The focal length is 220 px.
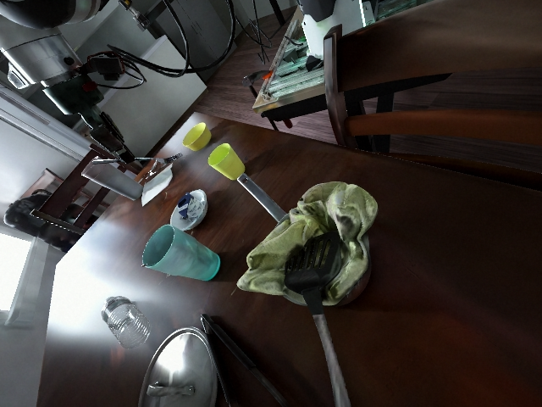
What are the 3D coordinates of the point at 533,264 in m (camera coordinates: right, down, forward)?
(0.300, 0.070, 0.250)

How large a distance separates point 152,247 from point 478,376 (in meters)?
0.51

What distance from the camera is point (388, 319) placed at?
0.29 m

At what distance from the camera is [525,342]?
0.23 meters

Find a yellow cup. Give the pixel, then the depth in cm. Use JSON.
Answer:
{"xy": [218, 155], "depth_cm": 63.0}

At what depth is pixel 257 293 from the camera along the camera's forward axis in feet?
1.36

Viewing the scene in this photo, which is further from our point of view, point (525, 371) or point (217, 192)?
point (217, 192)

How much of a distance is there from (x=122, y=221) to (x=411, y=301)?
3.307ft

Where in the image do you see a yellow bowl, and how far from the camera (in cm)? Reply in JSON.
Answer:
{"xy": [196, 131], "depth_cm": 90.6}

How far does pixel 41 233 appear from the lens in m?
1.57

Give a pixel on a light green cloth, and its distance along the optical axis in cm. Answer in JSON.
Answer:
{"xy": [324, 210], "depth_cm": 32.9}

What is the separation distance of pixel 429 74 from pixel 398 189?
175mm

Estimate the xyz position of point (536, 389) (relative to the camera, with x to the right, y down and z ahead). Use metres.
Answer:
(0.252, 0.177, 0.209)

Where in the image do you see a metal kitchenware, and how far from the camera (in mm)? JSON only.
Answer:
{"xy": [251, 186], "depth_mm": 432}

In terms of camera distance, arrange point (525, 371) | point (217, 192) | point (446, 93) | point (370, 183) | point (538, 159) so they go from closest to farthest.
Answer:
point (525, 371), point (370, 183), point (217, 192), point (538, 159), point (446, 93)

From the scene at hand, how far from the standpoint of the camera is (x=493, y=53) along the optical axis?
10.50 inches

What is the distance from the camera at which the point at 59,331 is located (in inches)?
28.25

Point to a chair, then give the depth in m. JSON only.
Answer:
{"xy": [489, 27], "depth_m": 0.258}

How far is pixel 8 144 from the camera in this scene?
161.2cm

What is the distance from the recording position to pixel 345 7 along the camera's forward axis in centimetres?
50.6

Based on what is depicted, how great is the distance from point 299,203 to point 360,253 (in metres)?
0.12

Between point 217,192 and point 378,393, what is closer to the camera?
point 378,393
